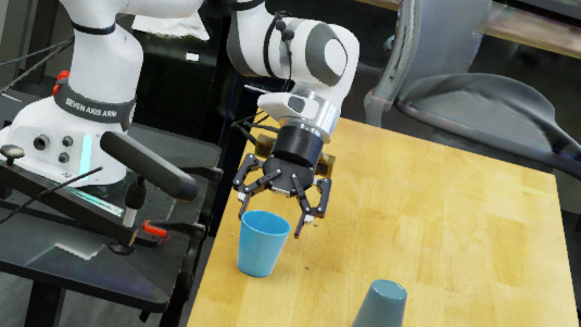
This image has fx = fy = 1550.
length estimate for the blue cup at pixel <260, 235> (metres): 0.10
the blue cup at pixel <260, 235> width across (metres): 0.07
